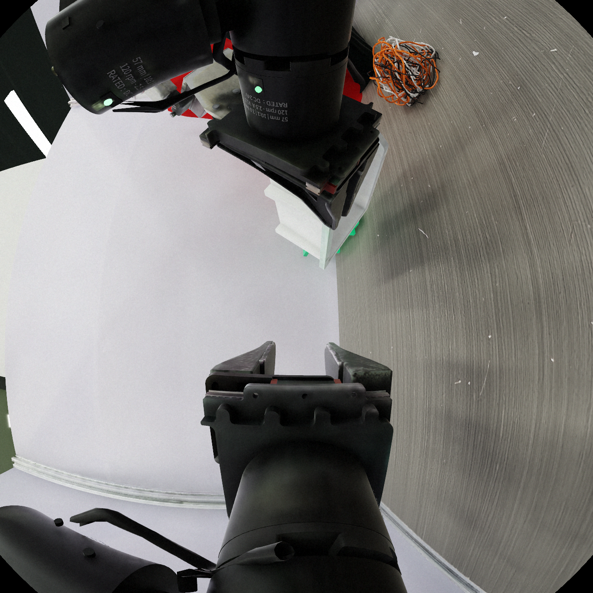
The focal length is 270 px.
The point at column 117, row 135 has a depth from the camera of 60.9cm.
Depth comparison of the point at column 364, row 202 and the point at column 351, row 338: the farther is the point at column 351, row 338.
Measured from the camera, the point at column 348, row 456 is 9.4cm away.
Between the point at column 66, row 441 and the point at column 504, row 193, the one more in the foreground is the point at column 504, row 193.
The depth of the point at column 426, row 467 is 27.3cm.
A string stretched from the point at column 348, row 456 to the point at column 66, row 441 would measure 76.4cm.
